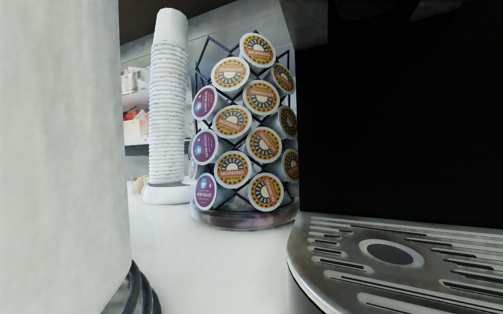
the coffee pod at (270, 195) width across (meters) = 0.050
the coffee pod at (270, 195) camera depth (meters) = 0.233
